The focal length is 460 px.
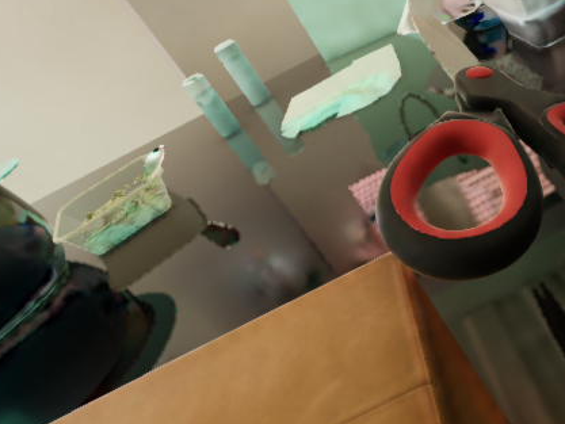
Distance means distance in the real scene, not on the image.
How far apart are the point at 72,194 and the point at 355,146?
0.616 metres

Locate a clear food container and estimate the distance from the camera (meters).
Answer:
[65, 226], 0.602 meters

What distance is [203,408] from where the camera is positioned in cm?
11.5

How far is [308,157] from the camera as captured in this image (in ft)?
1.524

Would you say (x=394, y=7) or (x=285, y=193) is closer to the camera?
(x=285, y=193)

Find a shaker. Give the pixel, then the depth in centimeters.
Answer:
(252, 86), 72.6 centimeters

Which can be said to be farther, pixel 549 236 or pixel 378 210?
pixel 549 236

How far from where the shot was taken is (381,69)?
537mm

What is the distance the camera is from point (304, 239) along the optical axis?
34.5 cm

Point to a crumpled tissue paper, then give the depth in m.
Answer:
(320,106), 0.559 m

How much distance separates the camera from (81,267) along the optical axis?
1.863 feet

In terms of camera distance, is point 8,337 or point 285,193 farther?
point 8,337

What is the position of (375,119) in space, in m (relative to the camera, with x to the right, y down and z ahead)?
(0.096, -0.092, 0.445)

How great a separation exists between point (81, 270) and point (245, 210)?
205mm

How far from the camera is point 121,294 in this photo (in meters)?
0.452

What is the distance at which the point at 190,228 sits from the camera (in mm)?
487

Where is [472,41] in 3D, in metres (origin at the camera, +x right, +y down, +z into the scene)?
(0.212, -0.193, 0.470)

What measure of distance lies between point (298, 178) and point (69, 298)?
0.238m

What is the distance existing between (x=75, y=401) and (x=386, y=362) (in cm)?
31.2

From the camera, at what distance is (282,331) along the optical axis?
118mm
